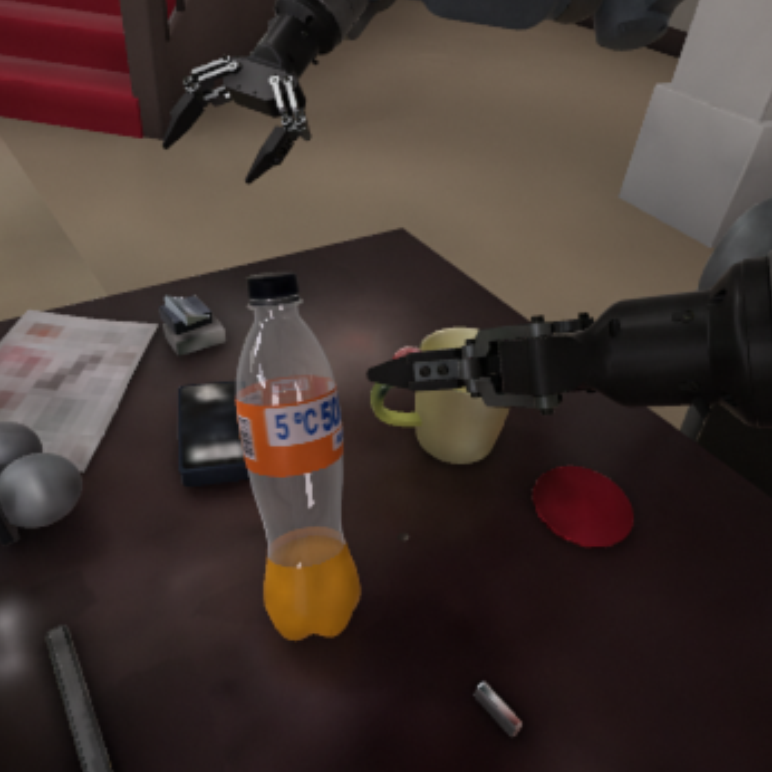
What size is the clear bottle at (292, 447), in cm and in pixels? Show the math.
Real span ≈ 21.5 cm
Edges: (276, 299), (313, 633)
Span in pixels = √((313 - 276)² + (633 - 299)²) = 336 px
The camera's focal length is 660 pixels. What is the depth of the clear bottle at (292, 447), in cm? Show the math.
Distance from the camera = focal length × real span / span in pixels = 660 × 21.5 / 336 = 42.2 cm
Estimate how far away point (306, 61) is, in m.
0.65
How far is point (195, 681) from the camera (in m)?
0.43
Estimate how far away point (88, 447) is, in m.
0.57
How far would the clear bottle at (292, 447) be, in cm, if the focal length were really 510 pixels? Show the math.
Distance from the camera = focal length × real span / span in pixels = 510 × 21.5 / 336 = 32.6 cm
